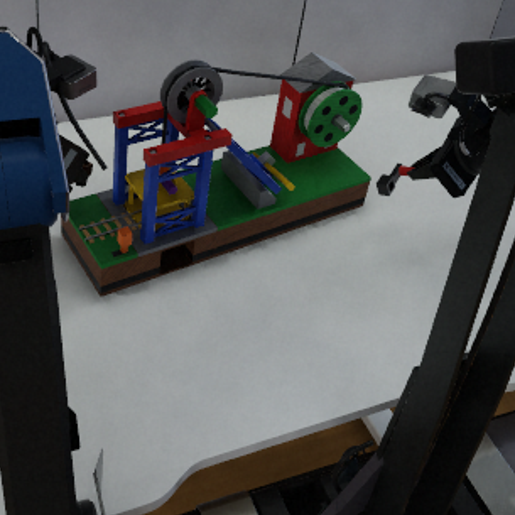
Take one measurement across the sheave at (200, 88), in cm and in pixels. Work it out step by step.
Real span ≈ 6.7 cm
Endpoints: (167, 108), (220, 77)
Span in the image = √((220 − 167)² + (108 − 77)²) = 61 px
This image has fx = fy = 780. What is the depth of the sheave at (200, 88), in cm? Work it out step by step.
Distance = focal length × real span / span in the image = 780 × 6.7 / 61 = 85.7 cm
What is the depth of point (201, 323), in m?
0.87
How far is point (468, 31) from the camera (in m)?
1.37
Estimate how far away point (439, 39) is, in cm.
135.1
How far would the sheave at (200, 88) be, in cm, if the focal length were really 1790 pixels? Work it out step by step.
Distance = focal length × real span / span in the image = 1790 × 6.7 / 61 = 196.6 cm
